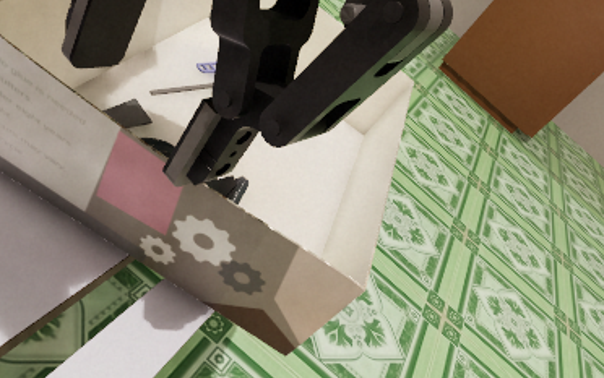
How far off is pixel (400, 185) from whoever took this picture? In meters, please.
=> From the viewpoint of this photo, pixel (400, 185) is 1.099 meters away.
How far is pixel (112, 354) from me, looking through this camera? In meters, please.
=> From where the picture was taken, pixel (112, 354) is about 0.233 meters away.
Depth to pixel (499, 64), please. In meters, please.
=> From the viewpoint of this photo, pixel (499, 64) is 1.831 meters away.
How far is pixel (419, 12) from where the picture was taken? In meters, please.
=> Pixel (419, 12) has a depth from the camera of 0.117 meters.
